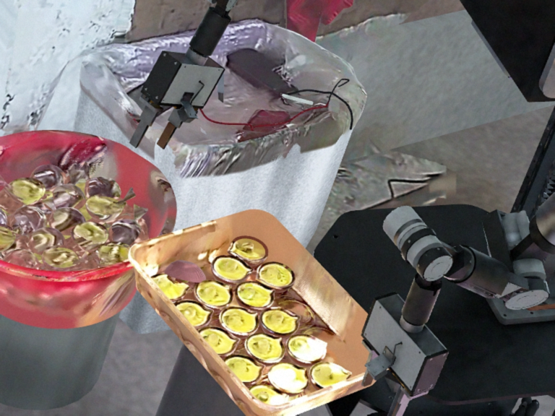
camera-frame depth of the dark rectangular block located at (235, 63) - 374 centimeters
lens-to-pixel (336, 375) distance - 311 centimeters
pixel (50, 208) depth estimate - 348 centimeters
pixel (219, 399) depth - 313 centimeters
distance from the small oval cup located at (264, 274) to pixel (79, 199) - 43 centimeters
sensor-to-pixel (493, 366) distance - 346 centimeters
